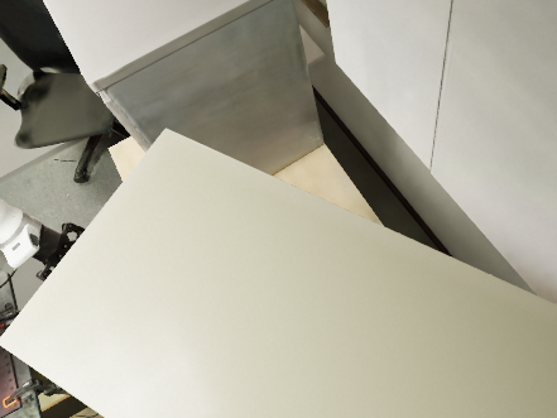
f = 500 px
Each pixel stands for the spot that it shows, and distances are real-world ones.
* **est. distance the spot at (503,390) to the spot at (23,53):** 2.66 m
* **measured depth of the spot at (101,66):** 1.06 m
* **the spot at (23,53) depth (from camera):** 2.57 m
* **the spot at (191,105) distance to camera:** 1.23 m
* **less depth (the spot at (503,390) vs the spot at (131,145)):** the spot at (503,390)
